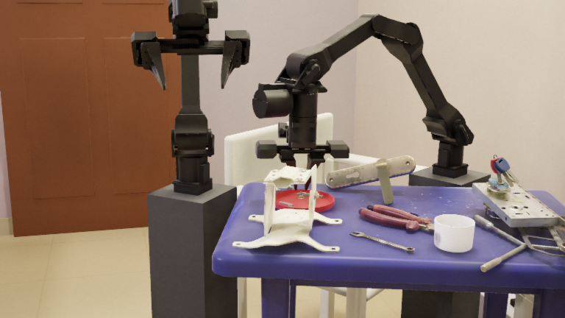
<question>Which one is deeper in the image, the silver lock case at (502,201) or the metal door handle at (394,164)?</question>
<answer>The metal door handle.</answer>
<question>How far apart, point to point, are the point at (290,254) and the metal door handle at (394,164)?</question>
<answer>About 425 millimeters.</answer>
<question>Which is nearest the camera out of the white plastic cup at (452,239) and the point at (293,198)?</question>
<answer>The white plastic cup at (452,239).</answer>
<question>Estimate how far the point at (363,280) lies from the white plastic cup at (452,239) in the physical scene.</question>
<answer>About 163 millimeters.</answer>
